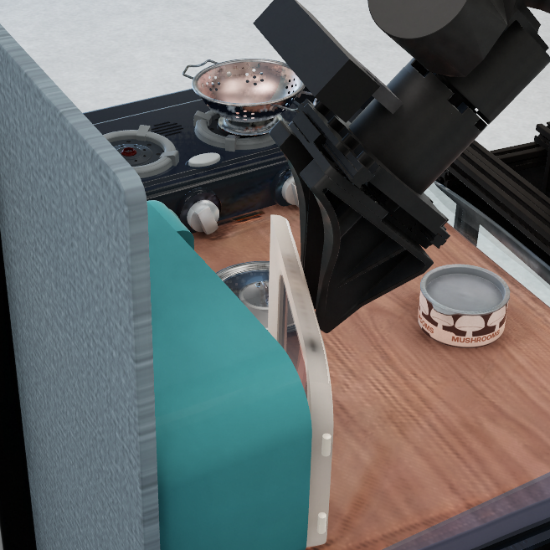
**Is distance camera to the mushroom can near (485, 331) smaller than 2m? (yes/no)**
yes

**How far does the camera sit from the silver colander near (241, 115)? No need to be exact.**
Somewhere near 1.04m.

**Camera-wise, the surface at (63, 242) or the stove knob near (208, 213), which is closer?**
Closer: the surface at (63, 242)

**Which one is more in the foreground, the surface at (241, 470) or the surface at (472, 344)?**
It looks like the surface at (241, 470) is nearer.

**Please report the distance between the lens and the surface at (277, 292). No need to be exact.**
About 0.75m.

**Is the surface at (172, 108) further away from the camera than the surface at (401, 348)? (yes/no)**
yes

**What's the distance from my viewpoint to the surface at (195, 189)? No need to be exact.**
Around 1.01m.

